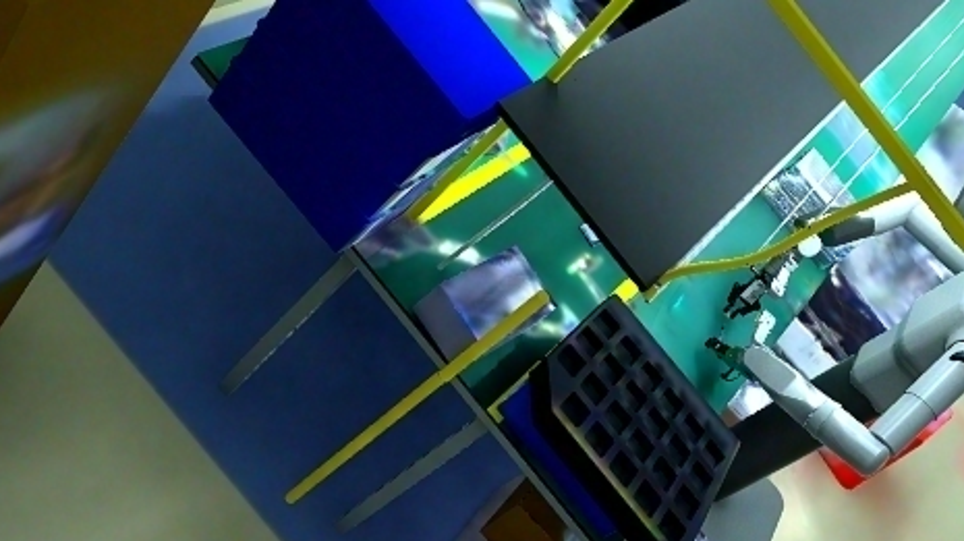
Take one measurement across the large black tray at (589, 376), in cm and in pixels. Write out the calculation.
Actual size ~ 45.9 cm
Edges: (559, 342), (705, 517)
Size in pixels = sqrt((705 - 559)**2 + (517 - 342)**2) = 228 px
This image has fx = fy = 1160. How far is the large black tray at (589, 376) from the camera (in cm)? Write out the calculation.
Distance = focal length * actual size / size in pixels = 1160 * 45.9 / 228 = 233.5 cm
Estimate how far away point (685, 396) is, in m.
2.49
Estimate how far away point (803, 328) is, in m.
3.89
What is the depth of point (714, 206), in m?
2.30
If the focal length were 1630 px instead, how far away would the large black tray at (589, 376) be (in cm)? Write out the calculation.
Distance = focal length * actual size / size in pixels = 1630 * 45.9 / 228 = 328.1 cm
